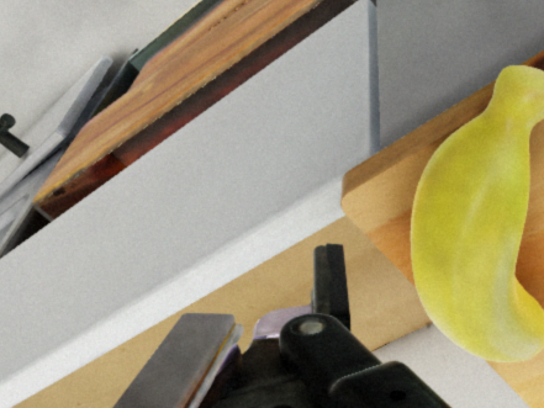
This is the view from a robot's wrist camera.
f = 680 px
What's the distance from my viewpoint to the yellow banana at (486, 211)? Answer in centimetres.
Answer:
16.0 centimeters
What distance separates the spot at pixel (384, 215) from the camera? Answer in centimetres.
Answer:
20.2 centimeters
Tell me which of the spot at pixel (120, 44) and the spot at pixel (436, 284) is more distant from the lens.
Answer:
the spot at pixel (120, 44)
